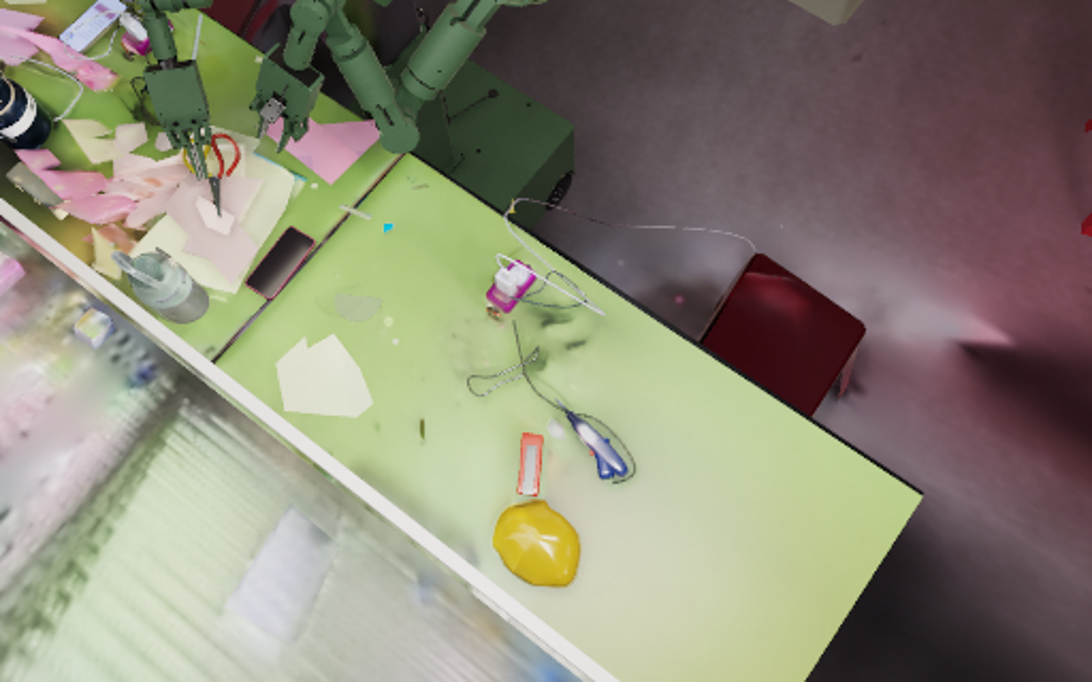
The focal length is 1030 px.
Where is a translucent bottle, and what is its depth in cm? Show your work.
Position in the image: (186, 314)
Edges: (163, 319), (205, 290)
Size in the image = √((205 - 163)² + (319 - 290)²) = 51 px
Real size ≈ 9.6 cm
Depth = focal length × real size / size in the image = 1030 × 9.6 / 51 = 193.9 cm
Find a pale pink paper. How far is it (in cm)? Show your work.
Position in the image: (199, 207)
Edges: (195, 242), (231, 211)
Size in the image = √((231 - 195)² + (242 - 211)²) = 48 px
Real size ≈ 9.6 cm
Depth = focal length × real size / size in the image = 1030 × 9.6 / 48 = 206.0 cm
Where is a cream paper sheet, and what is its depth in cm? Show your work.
Position in the image: (310, 371)
Edges: (279, 386), (359, 371)
Size in the image = √((359 - 279)² + (386 - 371)²) = 81 px
Real size ≈ 15.6 cm
Depth = focal length × real size / size in the image = 1030 × 15.6 / 81 = 198.4 cm
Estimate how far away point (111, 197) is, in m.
2.126
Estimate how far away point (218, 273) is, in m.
2.070
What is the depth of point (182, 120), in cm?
195.5
